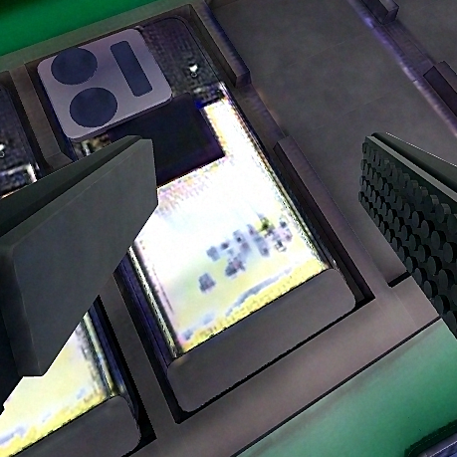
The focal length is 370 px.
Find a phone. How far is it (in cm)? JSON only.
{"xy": [208, 266], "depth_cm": 14.6}
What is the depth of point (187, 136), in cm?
16.4
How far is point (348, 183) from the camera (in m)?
0.171
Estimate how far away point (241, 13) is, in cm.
20.3
